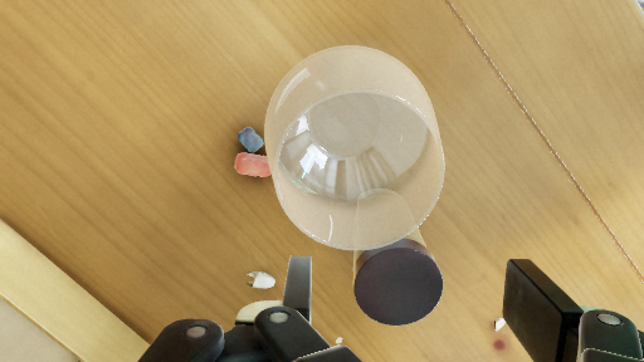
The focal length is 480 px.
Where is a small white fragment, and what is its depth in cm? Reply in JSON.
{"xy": [263, 283], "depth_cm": 33.1}
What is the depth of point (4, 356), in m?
0.267
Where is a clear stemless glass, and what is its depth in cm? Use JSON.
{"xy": [369, 175], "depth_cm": 28.8}
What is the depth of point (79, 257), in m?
0.328
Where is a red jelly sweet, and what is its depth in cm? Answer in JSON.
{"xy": [254, 165], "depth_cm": 29.1}
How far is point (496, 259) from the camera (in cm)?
33.0
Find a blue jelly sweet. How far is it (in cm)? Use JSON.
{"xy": [247, 133], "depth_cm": 29.2}
